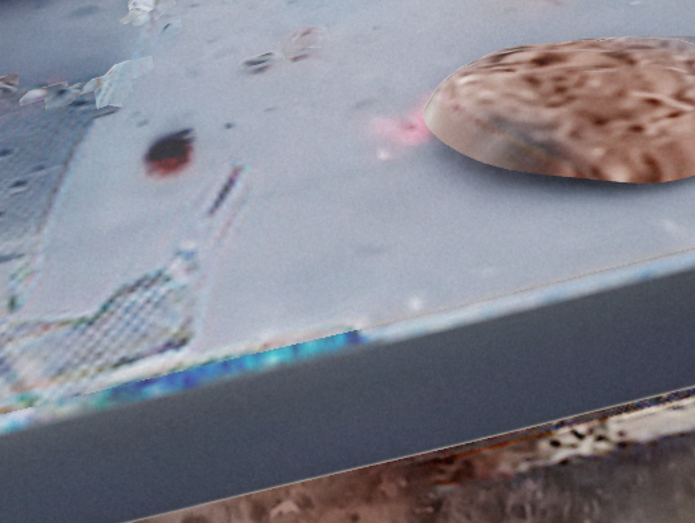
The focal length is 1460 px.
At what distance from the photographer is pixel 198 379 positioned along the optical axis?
0.26 metres

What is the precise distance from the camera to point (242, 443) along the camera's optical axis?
0.27m

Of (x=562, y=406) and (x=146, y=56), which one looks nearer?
(x=562, y=406)

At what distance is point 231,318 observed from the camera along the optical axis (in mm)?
269

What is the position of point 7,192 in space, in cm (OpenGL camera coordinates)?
(-7.4, 1.5, -32.1)

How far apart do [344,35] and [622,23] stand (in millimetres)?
66

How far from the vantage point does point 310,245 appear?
28.1 centimetres

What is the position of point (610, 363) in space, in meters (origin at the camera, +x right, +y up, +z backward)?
(0.048, -0.019, -0.266)

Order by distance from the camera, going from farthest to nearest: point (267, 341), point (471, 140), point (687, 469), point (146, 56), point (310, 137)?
point (687, 469) → point (146, 56) → point (310, 137) → point (471, 140) → point (267, 341)

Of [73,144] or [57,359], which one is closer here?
[57,359]

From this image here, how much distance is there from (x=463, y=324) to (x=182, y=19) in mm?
147

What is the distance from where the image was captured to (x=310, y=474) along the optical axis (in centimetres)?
27.4

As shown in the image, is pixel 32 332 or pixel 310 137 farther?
pixel 310 137

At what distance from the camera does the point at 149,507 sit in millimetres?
275

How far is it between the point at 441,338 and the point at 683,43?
3.67 inches

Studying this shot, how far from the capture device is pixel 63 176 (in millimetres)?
321

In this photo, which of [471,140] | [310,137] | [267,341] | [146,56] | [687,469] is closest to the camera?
[267,341]

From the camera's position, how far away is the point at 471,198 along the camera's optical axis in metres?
0.28

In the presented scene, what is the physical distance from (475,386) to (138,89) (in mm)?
125

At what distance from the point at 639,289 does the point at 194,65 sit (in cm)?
13.7

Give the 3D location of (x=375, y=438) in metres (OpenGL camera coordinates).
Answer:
(0.005, -0.033, -0.270)

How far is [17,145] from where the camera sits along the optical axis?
336mm

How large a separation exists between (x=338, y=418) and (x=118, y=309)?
0.05m
